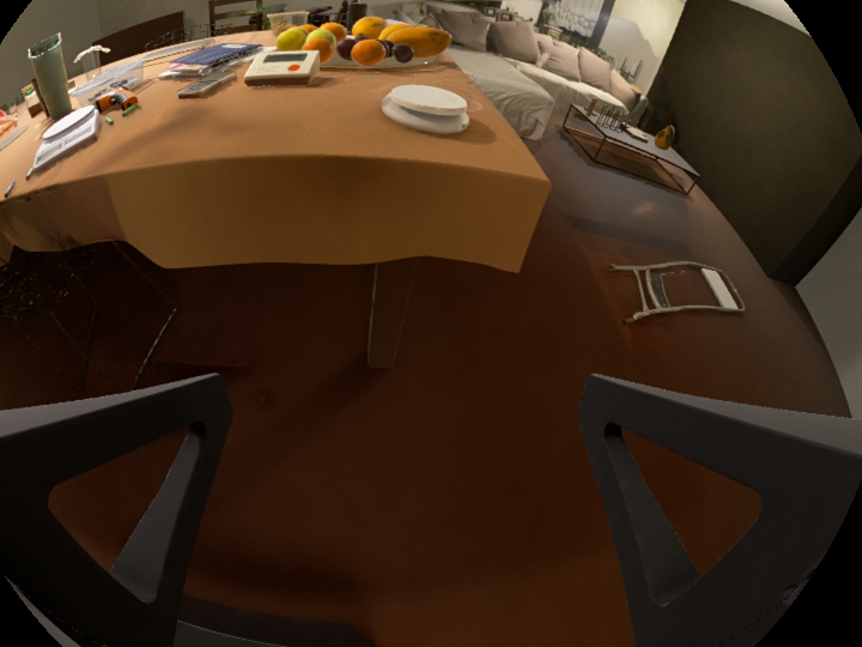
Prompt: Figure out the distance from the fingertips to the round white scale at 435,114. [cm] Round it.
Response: 43cm

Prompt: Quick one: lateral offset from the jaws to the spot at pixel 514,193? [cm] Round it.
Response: Right by 13cm

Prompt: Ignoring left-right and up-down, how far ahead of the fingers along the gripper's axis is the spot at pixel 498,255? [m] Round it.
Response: 0.40m

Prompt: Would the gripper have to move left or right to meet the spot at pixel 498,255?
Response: Right

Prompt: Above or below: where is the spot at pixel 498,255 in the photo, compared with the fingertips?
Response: Above

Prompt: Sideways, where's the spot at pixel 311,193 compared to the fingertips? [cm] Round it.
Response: Left by 11cm

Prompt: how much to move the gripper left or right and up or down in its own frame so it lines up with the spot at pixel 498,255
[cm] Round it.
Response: Right by 13cm, then down by 4cm

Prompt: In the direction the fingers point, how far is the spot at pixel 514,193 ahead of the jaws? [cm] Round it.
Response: 34cm

